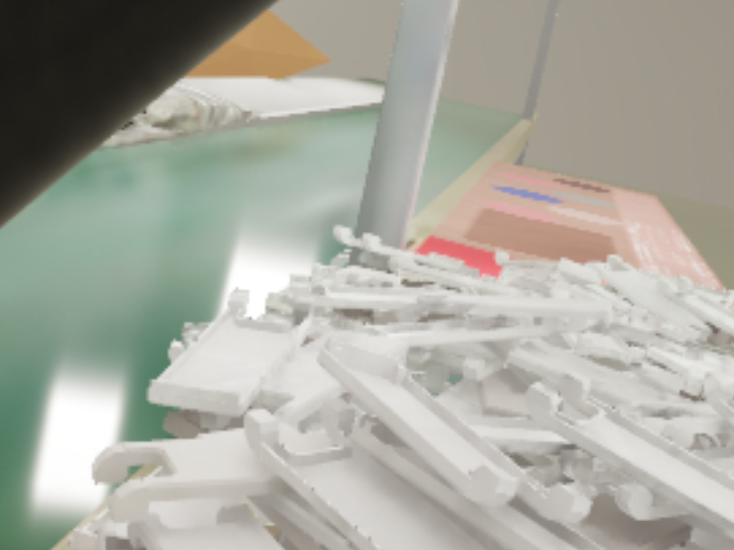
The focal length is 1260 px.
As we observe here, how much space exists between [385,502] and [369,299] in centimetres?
33.6

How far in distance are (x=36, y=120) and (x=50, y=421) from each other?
430 mm

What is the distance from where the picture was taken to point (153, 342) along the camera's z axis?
0.78m

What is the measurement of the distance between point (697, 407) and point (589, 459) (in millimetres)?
90

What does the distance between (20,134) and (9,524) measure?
324 millimetres

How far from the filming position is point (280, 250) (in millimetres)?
1168

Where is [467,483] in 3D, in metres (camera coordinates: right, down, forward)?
(0.028, 0.059, 0.362)

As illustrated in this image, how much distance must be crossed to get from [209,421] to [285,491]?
0.09 meters

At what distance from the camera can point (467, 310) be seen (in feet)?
2.11

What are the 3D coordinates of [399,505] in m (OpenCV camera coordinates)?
(0.010, 0.070, 0.390)

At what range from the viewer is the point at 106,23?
19.4cm

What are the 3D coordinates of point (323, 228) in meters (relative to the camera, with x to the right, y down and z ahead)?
(-0.046, -0.049, 1.344)

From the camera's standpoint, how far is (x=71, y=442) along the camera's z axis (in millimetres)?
584

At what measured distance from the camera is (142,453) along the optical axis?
1.352 feet

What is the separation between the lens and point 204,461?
1.330 feet

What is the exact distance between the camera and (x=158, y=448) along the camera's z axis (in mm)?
414

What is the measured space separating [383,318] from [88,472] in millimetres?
203

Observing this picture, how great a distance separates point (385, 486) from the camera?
40.0cm
